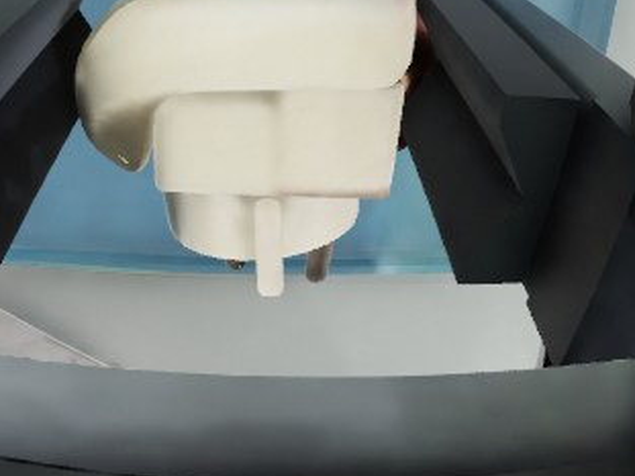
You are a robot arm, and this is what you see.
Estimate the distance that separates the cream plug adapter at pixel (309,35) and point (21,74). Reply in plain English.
From the cream plug adapter at pixel (309,35) to point (21,74) it is 38 mm.
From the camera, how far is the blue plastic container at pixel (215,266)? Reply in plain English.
The blue plastic container at pixel (215,266) sits 166 mm from the camera.
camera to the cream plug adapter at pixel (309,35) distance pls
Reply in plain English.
The camera sees the cream plug adapter at pixel (309,35) at a depth of 79 mm.
